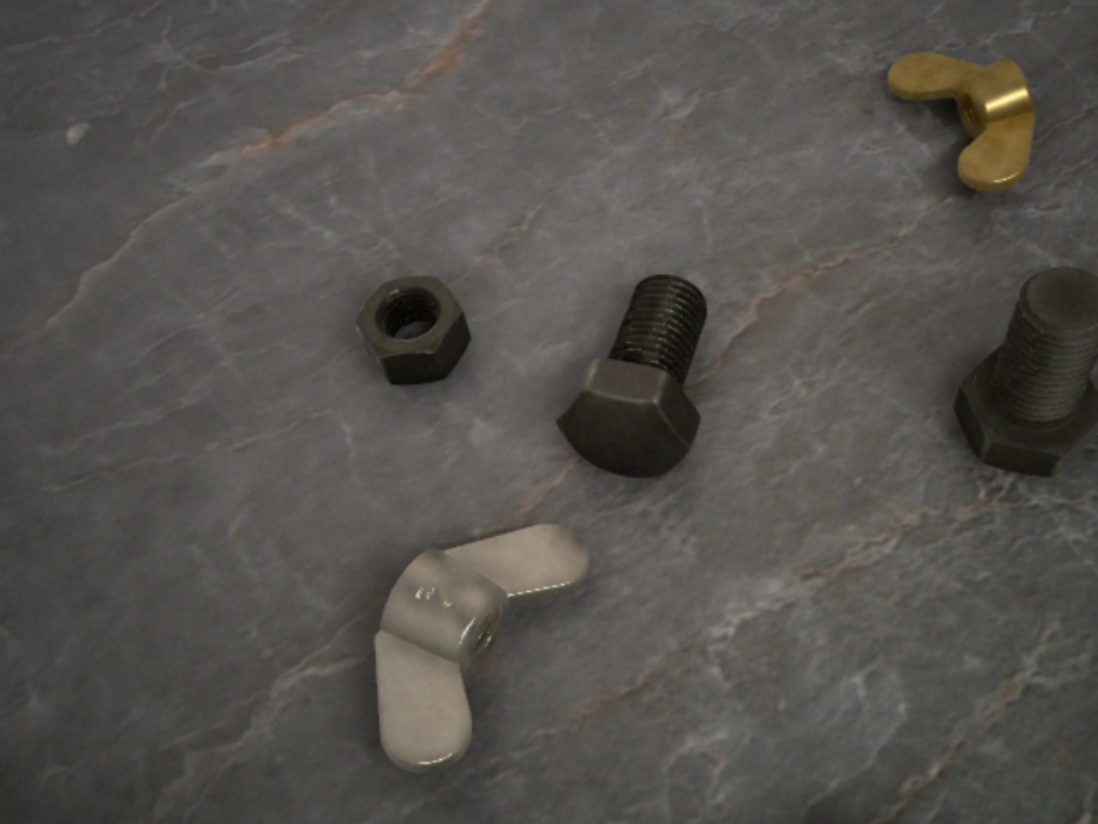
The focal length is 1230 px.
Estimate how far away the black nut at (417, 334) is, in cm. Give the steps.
True span ≈ 2.5 cm
Endpoints: (382, 281), (446, 377)
Span in pixels = sqrt((446 - 382)^2 + (377 - 281)^2) = 115 px
Distance from the camera = focal length * true span / span in pixels = 1230 * 2.5 / 115 = 26.7 cm
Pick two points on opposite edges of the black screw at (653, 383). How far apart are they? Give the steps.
True span ≈ 4.2 cm
Endpoints: (598, 468), (706, 302)
Span in pixels = sqrt((706 - 598)^2 + (468 - 302)^2) = 198 px
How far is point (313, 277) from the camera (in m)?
0.29
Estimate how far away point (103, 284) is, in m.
0.29
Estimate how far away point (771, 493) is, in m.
0.24
